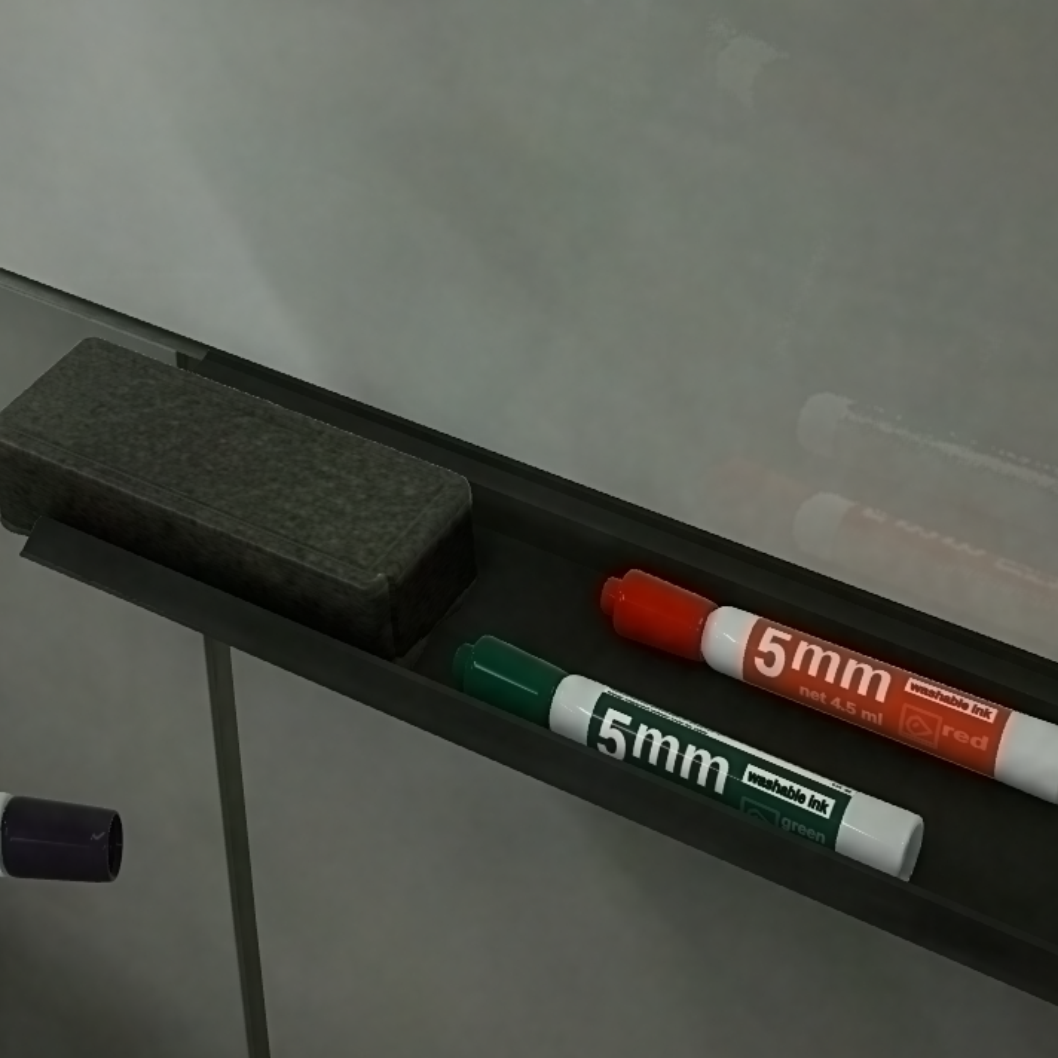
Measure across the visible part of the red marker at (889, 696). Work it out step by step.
Real size ≈ 1.6 cm
Edges: (876, 732), (901, 668)
Apparent size = √((901 − 876)² + (732 − 668)²) = 69 px
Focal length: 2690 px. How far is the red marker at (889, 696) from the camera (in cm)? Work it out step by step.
Distance = focal length × real size ÷ apparent size = 2690 × 1.6 ÷ 69 = 62.4 cm
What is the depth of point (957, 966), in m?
0.720
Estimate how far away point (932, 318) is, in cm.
59.7
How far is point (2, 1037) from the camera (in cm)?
107.3
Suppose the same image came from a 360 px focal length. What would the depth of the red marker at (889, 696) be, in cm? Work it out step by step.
Distance = focal length × real size ÷ apparent size = 360 × 1.6 ÷ 69 = 8.3 cm
